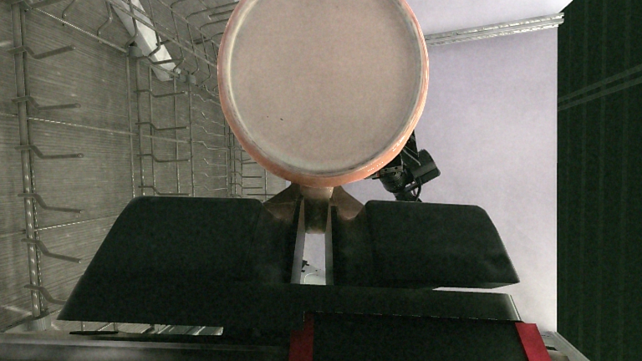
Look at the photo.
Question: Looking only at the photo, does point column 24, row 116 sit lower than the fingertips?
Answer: No.

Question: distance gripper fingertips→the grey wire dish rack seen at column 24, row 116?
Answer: I'd put it at 284 millimeters.

